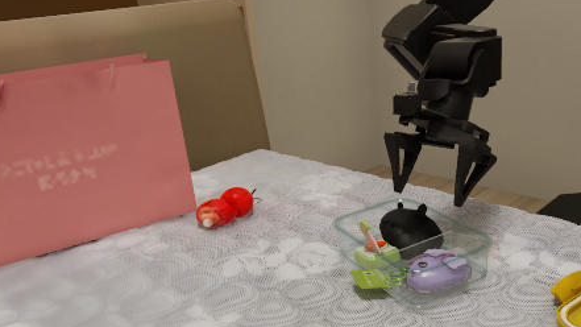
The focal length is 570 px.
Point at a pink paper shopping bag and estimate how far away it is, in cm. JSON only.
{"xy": [12, 164], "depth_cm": 81.5}
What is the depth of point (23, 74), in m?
0.900
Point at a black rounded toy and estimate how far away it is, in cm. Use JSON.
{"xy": [415, 230], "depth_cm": 73.7}
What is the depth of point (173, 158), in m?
0.940
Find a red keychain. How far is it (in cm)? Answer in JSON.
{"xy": [214, 211], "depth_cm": 89.9}
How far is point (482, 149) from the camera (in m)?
0.685
